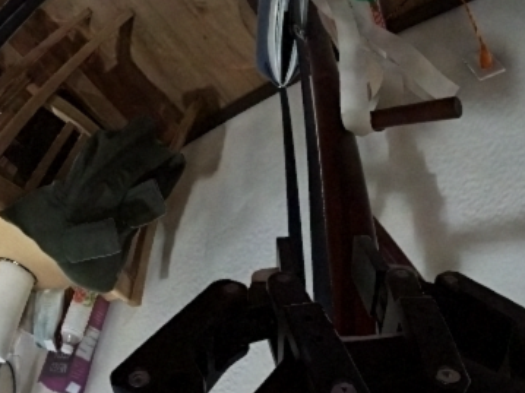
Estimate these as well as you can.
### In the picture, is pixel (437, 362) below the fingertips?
Yes

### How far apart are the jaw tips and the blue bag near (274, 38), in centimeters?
Roughly 44.0 cm

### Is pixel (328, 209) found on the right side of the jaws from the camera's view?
Yes

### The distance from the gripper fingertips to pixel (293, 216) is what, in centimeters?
Roughly 17.2 cm

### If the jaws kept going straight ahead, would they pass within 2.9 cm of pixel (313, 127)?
No

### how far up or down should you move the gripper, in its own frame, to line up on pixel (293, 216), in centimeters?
Down: 4.2 cm

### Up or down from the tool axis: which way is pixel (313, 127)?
Up

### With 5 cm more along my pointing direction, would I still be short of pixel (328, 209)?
Yes

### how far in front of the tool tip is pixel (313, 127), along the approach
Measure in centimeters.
Roughly 11.8 cm

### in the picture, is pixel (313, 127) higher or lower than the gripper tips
Higher

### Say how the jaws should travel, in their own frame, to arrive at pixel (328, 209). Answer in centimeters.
Right: 2.7 cm, down: 1.7 cm, forward: 11.5 cm

